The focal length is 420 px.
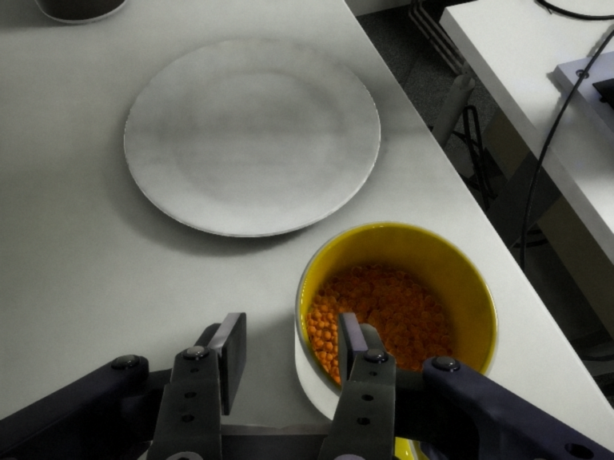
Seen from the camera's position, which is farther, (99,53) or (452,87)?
(452,87)

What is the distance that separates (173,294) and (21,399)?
100 mm

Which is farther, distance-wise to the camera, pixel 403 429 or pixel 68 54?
pixel 68 54

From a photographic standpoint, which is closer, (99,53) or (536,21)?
(99,53)

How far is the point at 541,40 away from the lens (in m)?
0.608

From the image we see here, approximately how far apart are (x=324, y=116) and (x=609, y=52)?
49.9cm

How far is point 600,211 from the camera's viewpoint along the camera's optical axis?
1.573 ft

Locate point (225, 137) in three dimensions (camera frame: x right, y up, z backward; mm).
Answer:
(-64, 72, -323)

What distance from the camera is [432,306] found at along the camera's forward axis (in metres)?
0.214

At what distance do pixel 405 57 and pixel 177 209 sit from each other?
163.3cm

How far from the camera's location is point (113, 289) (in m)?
0.269

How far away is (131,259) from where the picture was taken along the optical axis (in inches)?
10.99

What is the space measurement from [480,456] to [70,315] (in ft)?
0.823

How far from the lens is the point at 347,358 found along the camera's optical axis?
128mm

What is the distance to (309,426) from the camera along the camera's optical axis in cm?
9.1

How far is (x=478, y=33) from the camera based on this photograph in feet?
2.007

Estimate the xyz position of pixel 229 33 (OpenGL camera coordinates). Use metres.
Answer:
(-0.071, 0.183, -0.386)
